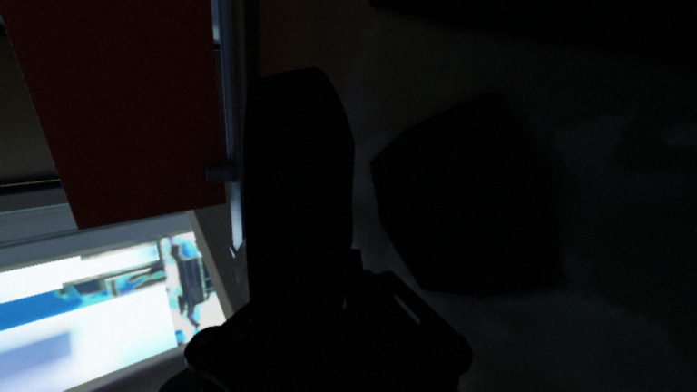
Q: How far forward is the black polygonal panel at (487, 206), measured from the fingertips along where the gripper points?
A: About 9.7 centimeters
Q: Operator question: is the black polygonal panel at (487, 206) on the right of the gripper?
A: Yes
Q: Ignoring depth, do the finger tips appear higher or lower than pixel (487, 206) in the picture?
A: Lower
